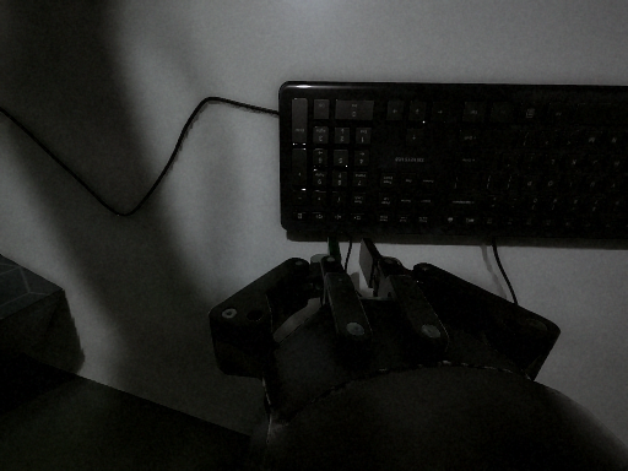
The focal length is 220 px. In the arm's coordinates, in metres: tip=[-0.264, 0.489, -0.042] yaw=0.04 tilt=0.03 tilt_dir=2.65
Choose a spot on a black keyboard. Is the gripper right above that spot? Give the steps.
Black keyboard: pixel (526, 147)
Where the gripper would land: (341, 226)
Offset right in the image: about 0.162 m
Offset up in the image: about 0.082 m
Image right, in the arm's axes = (cos(yaw), sin(yaw)) = (cos(0.04), sin(0.04)) = (0.999, 0.040)
Image up, in the arm's axes = (-sin(yaw), cos(yaw)) = (-0.040, 0.999)
Move = offset right * image right + offset up * image up = 0.162 * (0.999, 0.040) + 0.082 * (-0.040, 0.999) = (0.159, 0.088) m
Target = tip + move = (-0.264, 0.489) + (0.159, 0.088) = (-0.105, 0.577) m
Distance to move = sqrt(0.159^2 + 0.088^2) = 0.182 m
Lined up (within 0.02 m)? 0.182 >= 0.02, so no
